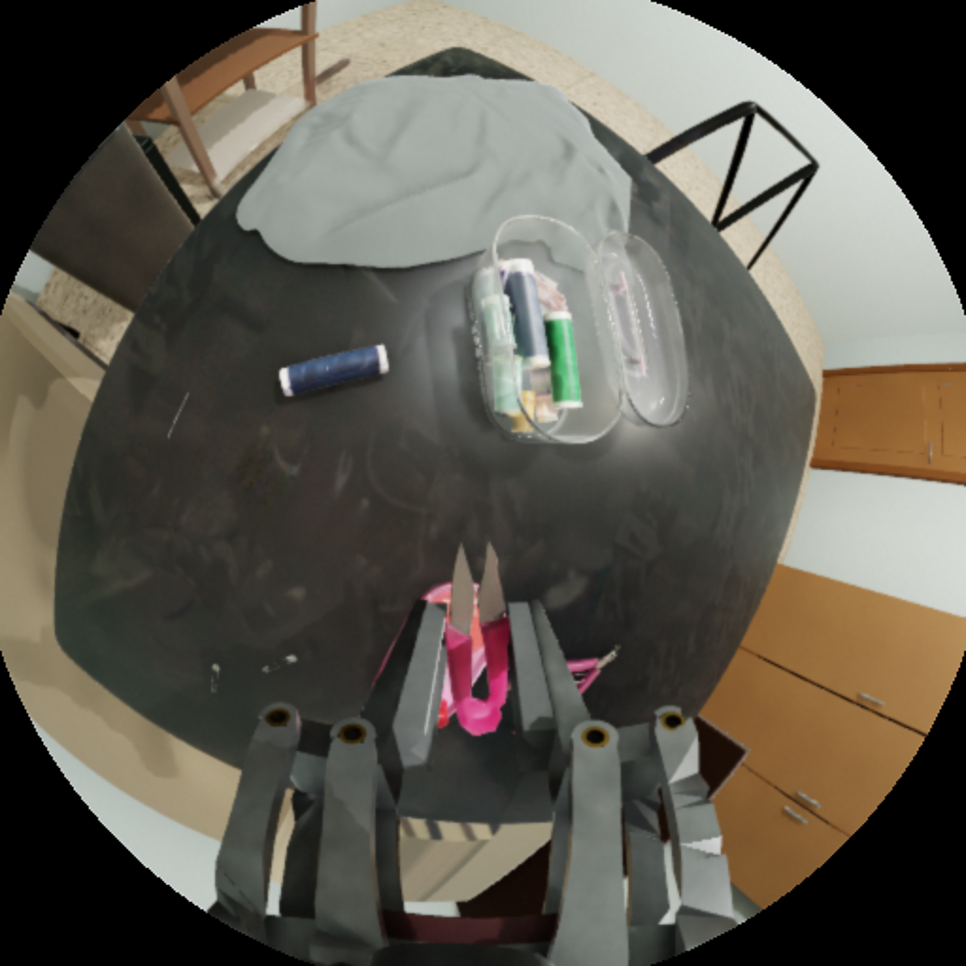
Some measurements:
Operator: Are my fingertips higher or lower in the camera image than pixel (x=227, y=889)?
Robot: Higher.
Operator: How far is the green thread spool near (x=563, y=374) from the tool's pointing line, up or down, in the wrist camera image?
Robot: Up: 10.2cm.
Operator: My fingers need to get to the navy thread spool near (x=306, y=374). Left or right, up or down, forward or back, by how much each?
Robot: Left: 9.1cm, up: 10.2cm, forward: 5.8cm.
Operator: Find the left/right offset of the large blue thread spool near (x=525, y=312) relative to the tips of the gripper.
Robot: Right: 2.6cm.
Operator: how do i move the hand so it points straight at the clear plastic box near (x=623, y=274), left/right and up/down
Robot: Right: 9.4cm, up: 17.5cm.
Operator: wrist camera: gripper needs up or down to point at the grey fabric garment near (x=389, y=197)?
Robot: Up.
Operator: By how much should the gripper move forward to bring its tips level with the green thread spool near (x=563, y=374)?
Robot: Approx. 8.7cm.
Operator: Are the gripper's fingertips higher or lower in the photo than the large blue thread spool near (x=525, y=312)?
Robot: Lower.
